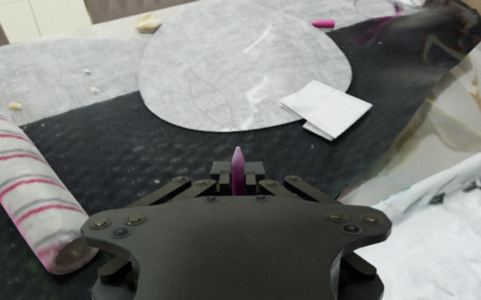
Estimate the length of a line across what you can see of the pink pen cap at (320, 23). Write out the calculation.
Physical span: about 4.3 cm
Opposite edges: (311, 23), (335, 23)
Apparent span = 335 - 311 = 24 px
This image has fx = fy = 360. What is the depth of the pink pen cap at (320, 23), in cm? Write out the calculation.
Depth = focal length * physical span / apparent span = 360 * 4.3 / 24 = 64.5 cm
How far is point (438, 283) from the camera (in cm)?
30.5
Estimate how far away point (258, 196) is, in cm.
11.9
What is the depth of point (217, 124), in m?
0.47
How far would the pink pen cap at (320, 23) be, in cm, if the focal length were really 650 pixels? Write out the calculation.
Depth = focal length * physical span / apparent span = 650 * 4.3 / 24 = 116.5 cm
